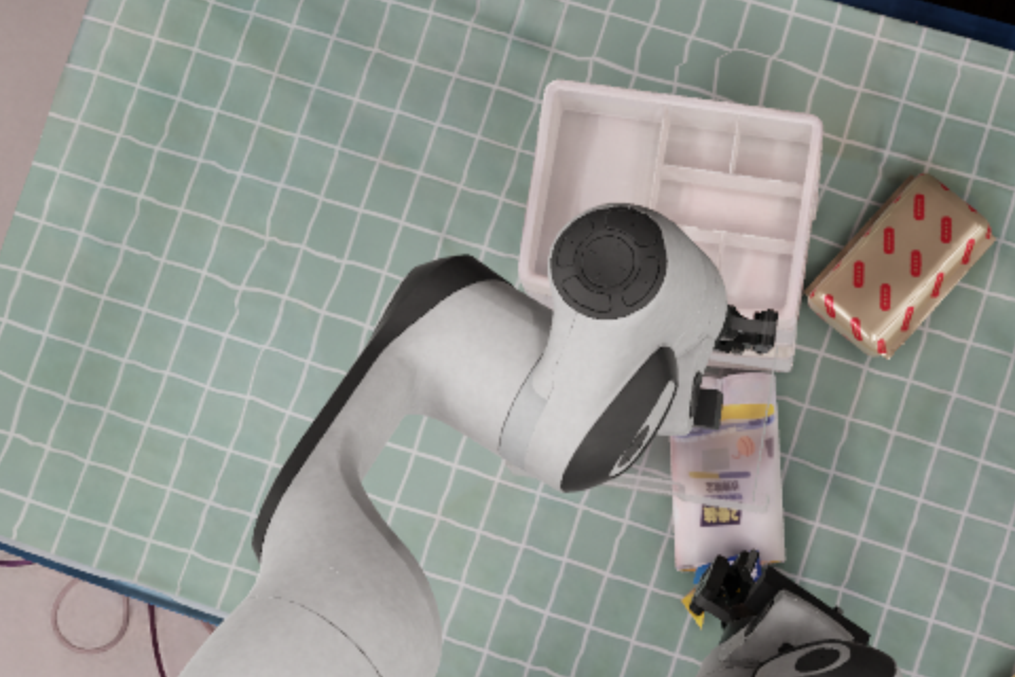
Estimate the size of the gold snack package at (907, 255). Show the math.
Actual span ≈ 15.3 cm
Opposite edges: (839, 332), (960, 198)
Span in the image = √((960 - 839)² + (332 - 198)²) = 181 px
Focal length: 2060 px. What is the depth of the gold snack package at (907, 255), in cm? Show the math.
Distance from the camera = focal length × actual span / span in the image = 2060 × 15.3 / 181 = 174.1 cm
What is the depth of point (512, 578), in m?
1.792
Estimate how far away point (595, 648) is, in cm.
177.8
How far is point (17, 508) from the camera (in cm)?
183.7
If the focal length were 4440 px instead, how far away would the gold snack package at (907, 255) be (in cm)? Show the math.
Distance from the camera = focal length × actual span / span in the image = 4440 × 15.3 / 181 = 375.3 cm
